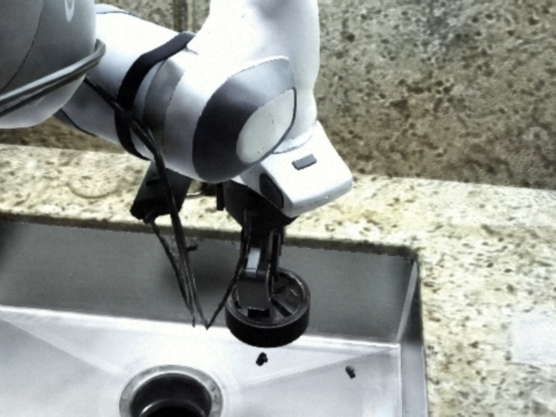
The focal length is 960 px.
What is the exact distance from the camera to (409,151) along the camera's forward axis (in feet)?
3.69

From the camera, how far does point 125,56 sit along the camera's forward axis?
68.7cm

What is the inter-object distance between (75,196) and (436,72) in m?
0.43

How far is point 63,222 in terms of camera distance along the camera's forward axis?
1.08 m

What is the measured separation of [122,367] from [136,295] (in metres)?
0.09

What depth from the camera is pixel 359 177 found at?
1.15 meters

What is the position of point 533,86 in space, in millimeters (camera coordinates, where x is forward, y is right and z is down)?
(1060, 281, -135)

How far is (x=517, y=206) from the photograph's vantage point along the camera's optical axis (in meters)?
1.12

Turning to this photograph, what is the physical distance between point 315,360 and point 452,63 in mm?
375

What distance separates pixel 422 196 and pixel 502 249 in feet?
0.39

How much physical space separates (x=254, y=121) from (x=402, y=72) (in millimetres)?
424

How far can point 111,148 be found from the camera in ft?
3.81

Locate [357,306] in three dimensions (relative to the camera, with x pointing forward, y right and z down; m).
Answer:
(1.116, 0.092, 0.114)

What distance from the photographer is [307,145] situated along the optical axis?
0.79m

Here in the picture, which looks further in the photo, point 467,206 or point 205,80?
point 467,206

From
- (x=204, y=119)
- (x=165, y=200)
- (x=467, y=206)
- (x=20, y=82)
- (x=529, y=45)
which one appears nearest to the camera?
(x=20, y=82)

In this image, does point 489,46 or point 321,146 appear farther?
point 489,46

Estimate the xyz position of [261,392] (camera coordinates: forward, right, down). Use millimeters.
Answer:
(1089, -19, 209)

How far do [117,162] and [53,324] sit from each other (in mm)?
209

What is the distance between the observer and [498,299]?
3.256 feet

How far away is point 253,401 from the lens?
3.539 feet

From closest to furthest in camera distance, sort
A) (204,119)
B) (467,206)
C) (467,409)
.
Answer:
(204,119) → (467,409) → (467,206)

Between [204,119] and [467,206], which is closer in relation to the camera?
[204,119]
